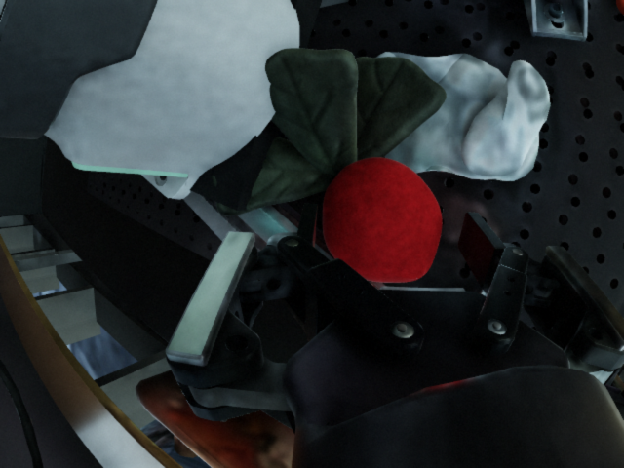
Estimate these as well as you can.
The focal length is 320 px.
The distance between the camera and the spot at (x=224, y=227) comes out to 21.2cm.
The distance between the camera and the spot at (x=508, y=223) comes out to 16.4cm.
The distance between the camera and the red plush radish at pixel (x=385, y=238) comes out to 15.0cm.
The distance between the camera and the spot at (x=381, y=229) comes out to 14.9cm.
